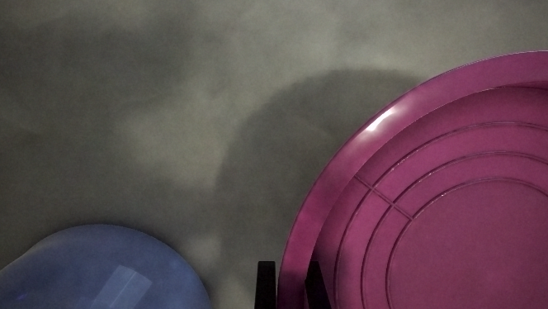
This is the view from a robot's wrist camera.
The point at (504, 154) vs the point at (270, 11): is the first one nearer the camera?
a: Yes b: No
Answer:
a
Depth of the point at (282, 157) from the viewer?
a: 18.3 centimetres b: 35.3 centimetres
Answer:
a
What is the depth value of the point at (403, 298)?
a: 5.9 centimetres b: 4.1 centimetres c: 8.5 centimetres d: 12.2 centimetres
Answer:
d
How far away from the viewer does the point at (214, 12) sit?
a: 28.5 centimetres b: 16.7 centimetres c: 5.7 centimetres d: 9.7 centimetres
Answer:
b
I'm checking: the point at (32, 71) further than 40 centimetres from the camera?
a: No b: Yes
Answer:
a
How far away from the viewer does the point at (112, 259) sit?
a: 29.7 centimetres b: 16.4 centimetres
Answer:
b
